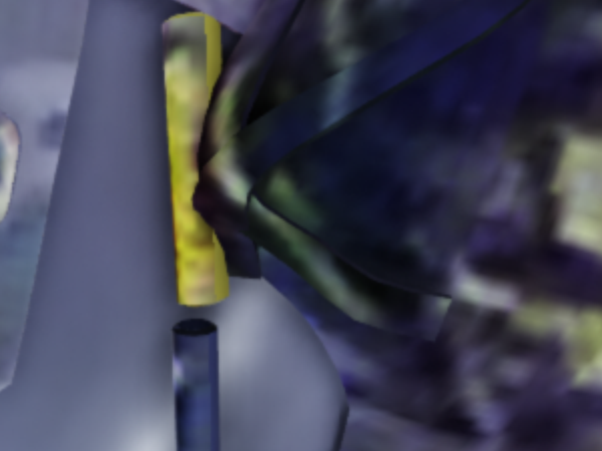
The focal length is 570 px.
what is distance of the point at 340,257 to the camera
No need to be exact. 14cm.
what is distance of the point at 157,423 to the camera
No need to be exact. 16cm.
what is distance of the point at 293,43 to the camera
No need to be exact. 13cm.
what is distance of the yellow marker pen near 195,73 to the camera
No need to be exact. 13cm.
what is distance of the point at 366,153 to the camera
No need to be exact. 14cm.
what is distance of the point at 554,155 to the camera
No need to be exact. 14cm.
